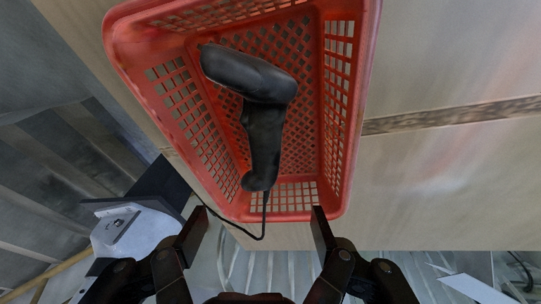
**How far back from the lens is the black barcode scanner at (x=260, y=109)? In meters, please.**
It's roughly 0.161 meters from the lens.

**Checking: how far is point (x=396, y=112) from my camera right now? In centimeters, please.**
21.0 centimeters from the camera.

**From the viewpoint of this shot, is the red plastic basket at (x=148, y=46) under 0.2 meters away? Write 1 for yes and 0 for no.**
1

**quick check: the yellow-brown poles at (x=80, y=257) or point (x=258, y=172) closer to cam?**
Point (x=258, y=172) is the nearer one.

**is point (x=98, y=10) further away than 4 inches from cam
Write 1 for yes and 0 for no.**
1

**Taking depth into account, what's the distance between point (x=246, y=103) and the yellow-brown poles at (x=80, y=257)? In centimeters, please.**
201.5 centimeters

